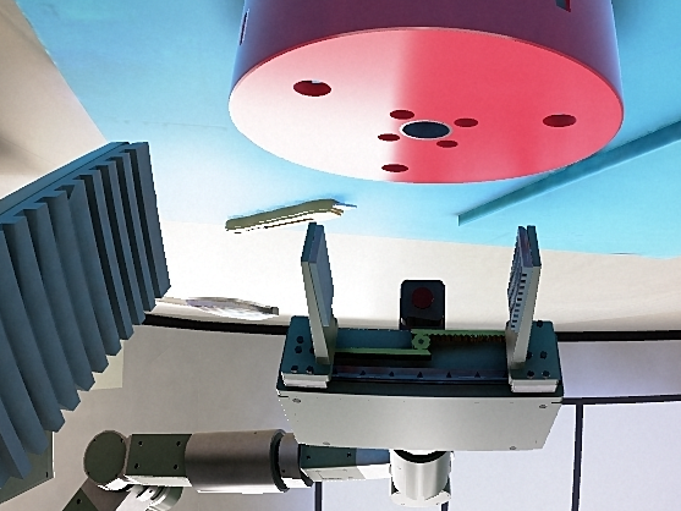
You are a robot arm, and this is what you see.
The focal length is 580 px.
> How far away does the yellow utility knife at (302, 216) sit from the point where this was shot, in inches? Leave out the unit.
16.1
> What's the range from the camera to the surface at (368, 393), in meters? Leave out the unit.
0.297
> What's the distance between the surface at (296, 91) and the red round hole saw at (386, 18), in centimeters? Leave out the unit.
4.0
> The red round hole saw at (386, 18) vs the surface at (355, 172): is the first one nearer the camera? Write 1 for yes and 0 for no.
1
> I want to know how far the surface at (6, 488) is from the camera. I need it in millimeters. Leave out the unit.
328
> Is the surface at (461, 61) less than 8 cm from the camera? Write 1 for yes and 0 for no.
0
